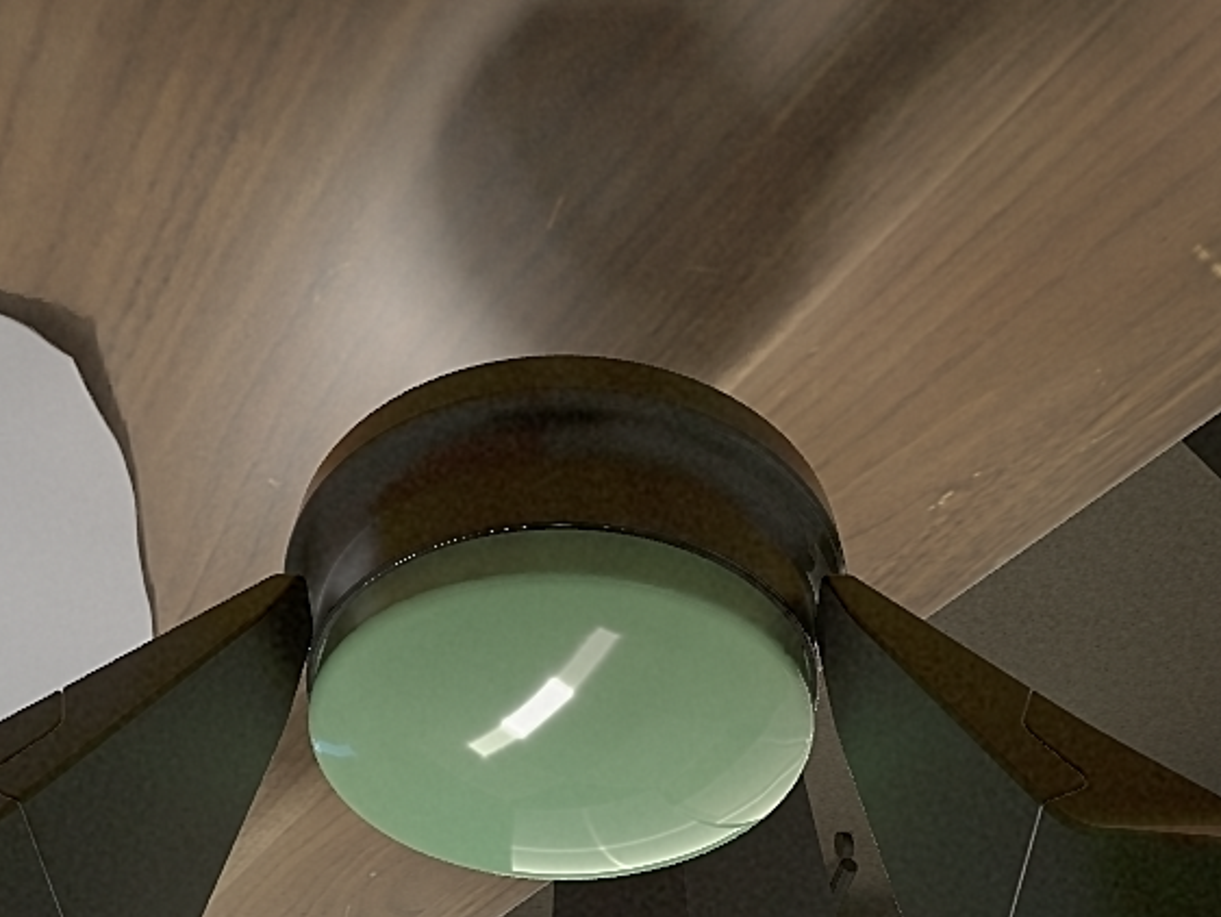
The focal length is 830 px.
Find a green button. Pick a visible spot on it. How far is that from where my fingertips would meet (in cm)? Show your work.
Where the fingertips would meet: pixel (553, 608), depth ≈ 11.9 cm
Green button: pixel (650, 581), depth ≈ 9.5 cm
Forward = object depth - fingertip depth = 9.5 - 11.9 = -2.4 cm
Right of the fingertips ≈ 1.3 cm
Down from the fingertips ≈ -0.7 cm
Distance = √(forward² + right² + down²) = √((-2.4)² + 1.3² + (-0.7)²) = 2.8 cm
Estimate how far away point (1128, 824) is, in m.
0.062
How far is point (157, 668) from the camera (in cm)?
8.8
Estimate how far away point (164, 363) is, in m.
0.205
